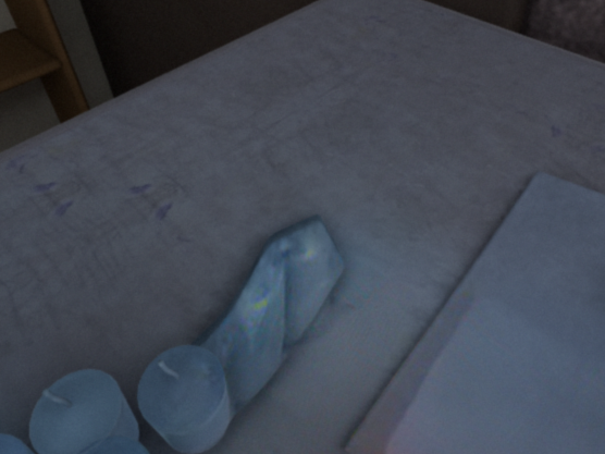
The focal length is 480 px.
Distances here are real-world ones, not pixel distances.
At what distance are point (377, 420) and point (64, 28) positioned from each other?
1.55m

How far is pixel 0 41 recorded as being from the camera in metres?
1.24

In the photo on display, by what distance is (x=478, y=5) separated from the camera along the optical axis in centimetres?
54.2

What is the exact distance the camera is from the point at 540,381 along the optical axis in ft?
0.83

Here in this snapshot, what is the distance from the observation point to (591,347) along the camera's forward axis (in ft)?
0.87

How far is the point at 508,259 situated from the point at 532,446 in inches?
4.23

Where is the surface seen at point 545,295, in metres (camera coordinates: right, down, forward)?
(0.139, 0.038, 0.285)

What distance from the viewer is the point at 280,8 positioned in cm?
77.8

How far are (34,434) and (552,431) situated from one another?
9.07 inches

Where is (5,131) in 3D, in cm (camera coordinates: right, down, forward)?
(-91.0, -29.9, 143.5)

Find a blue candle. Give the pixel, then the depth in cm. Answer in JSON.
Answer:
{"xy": [81, 393], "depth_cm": 20.8}

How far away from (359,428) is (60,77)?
1310 mm

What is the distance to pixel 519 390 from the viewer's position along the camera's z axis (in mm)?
251

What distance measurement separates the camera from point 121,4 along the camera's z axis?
119.2 cm

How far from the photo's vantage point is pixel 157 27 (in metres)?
1.12
